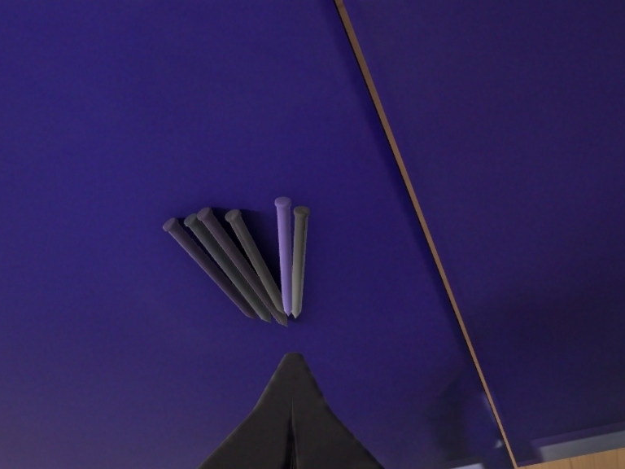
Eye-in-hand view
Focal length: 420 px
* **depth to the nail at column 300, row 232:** 5.2 inches
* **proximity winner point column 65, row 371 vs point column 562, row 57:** point column 562, row 57
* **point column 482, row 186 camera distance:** 5.0 inches
